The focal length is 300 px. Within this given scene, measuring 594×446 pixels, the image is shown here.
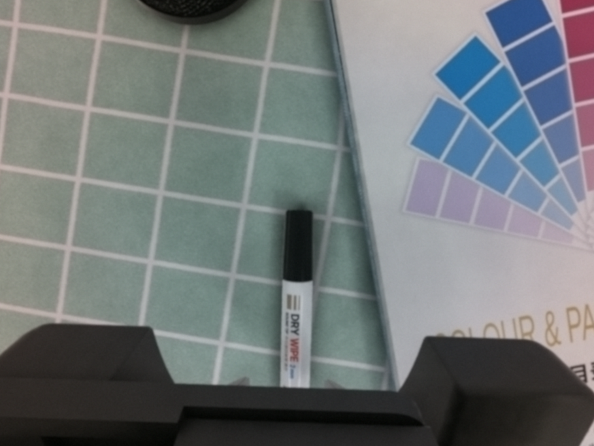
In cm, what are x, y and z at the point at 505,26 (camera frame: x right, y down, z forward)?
(9.7, -9.2, 14.4)

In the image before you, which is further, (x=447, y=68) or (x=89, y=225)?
(x=89, y=225)

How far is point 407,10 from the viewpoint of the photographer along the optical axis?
0.143 m

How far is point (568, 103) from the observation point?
14.5 cm

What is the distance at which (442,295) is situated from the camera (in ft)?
0.488

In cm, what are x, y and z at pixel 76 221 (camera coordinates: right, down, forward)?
(-12.3, -0.1, 16.7)

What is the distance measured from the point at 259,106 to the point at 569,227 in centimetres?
16.5

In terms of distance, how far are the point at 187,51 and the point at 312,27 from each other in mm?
69

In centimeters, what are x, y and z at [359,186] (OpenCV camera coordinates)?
(3.3, -2.0, 16.2)

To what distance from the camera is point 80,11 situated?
0.535 feet

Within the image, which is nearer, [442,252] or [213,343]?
[442,252]

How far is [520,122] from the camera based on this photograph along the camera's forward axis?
0.146m

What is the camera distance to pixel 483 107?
0.477 feet

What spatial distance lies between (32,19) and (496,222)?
0.872 feet

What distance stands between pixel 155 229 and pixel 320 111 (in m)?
0.112

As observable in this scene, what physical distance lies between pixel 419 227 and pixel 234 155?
103mm

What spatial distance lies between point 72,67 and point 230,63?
87 mm

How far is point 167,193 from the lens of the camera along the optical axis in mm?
167

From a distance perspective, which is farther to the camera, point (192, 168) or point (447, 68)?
point (192, 168)

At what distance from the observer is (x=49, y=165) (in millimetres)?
166

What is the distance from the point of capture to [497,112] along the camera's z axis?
14.5 cm
